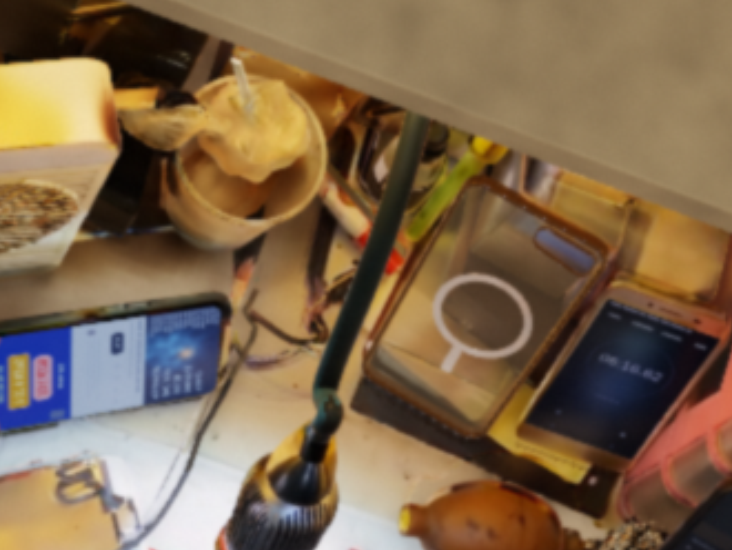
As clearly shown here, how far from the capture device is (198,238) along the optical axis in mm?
1486

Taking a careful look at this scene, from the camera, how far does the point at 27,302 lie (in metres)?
1.473

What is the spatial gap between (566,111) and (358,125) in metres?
0.681

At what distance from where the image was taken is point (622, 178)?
879 mm

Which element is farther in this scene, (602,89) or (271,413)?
(271,413)

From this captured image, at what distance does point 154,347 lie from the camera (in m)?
1.442

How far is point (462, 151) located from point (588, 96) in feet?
2.198

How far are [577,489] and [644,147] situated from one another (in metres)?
0.660

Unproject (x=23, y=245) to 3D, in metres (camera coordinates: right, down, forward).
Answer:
(-0.177, -0.016, 1.405)

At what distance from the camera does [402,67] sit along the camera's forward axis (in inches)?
34.04

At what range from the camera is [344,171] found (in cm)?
154.1

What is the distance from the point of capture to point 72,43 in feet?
4.674

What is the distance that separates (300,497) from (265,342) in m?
0.296

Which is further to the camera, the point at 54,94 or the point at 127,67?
the point at 127,67

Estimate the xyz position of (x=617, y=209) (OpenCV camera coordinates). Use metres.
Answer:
(0.133, -0.035, 1.423)

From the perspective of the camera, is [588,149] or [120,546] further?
[120,546]

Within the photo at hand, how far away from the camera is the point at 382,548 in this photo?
1.484m

